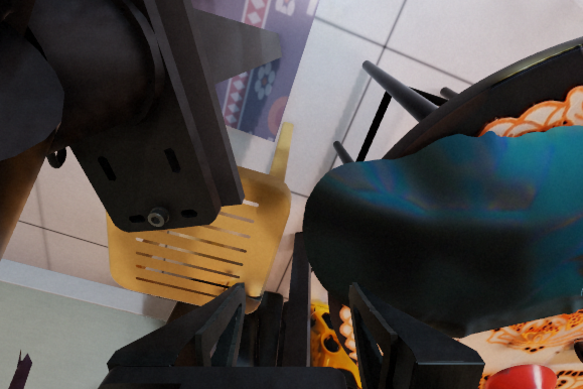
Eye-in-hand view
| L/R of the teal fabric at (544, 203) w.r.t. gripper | right |
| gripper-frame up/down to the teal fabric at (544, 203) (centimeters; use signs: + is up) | 3.6 |
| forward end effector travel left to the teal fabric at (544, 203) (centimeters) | 4.9 |
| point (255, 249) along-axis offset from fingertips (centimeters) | 34.5 |
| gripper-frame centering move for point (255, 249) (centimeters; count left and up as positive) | (8.8, -18.2) |
